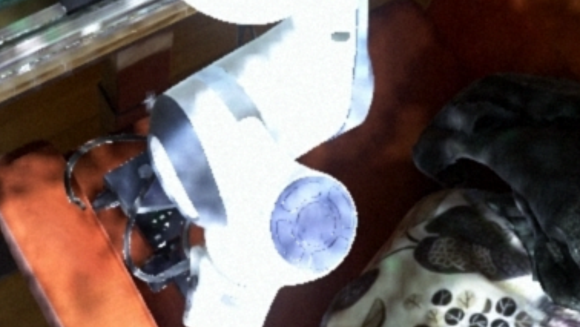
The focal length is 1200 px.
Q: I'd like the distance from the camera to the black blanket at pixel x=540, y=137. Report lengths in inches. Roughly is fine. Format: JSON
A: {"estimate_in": 46}
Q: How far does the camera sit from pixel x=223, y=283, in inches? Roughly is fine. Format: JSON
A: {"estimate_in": 38}
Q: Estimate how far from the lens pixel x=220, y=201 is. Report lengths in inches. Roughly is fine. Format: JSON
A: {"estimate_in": 34}
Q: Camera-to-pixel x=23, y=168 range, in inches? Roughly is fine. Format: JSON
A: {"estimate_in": 50}
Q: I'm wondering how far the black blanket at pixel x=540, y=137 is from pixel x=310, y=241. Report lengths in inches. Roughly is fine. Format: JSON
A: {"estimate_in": 15}
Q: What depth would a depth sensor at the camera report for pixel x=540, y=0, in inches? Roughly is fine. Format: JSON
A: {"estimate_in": 56}
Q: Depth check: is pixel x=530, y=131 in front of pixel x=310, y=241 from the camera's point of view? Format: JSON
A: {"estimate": false}
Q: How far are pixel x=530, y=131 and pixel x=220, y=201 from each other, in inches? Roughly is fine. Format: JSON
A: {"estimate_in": 17}
